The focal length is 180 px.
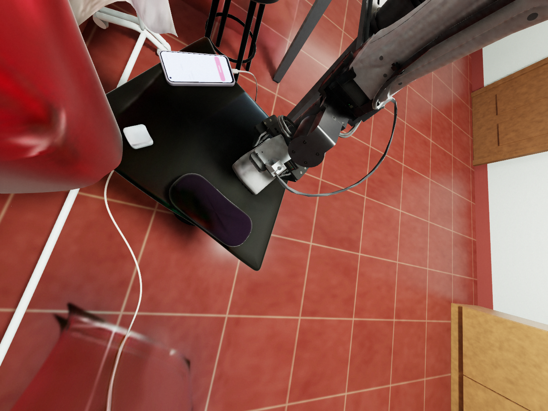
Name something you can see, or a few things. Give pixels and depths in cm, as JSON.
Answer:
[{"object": "dark pouch", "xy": [186, 195], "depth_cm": 37.4}, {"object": "black stool", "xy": [261, 8], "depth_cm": 70.4}, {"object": "smartphone", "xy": [195, 65], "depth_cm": 44.3}]

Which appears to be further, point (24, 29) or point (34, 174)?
point (34, 174)

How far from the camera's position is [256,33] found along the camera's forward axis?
0.799m

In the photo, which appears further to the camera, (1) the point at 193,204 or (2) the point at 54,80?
(1) the point at 193,204

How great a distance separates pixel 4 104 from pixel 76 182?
0.511ft

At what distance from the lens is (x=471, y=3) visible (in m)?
0.121

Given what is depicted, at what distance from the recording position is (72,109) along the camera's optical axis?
20.0 centimetres

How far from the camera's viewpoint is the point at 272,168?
32.4cm

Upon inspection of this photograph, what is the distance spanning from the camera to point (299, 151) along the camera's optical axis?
280 mm

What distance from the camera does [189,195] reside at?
0.377 metres

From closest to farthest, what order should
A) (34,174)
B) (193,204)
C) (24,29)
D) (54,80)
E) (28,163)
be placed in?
(24,29), (54,80), (28,163), (34,174), (193,204)

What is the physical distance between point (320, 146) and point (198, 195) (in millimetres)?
263

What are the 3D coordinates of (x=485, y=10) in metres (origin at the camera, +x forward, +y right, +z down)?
(0.115, 0.132, -0.121)

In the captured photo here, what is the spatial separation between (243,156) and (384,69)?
329 mm

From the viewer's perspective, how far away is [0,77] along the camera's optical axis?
0.124 meters

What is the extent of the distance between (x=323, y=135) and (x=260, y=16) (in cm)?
82.8

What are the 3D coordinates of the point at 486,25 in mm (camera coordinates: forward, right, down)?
(124, 143, -121)

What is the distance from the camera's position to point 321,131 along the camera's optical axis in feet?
0.800
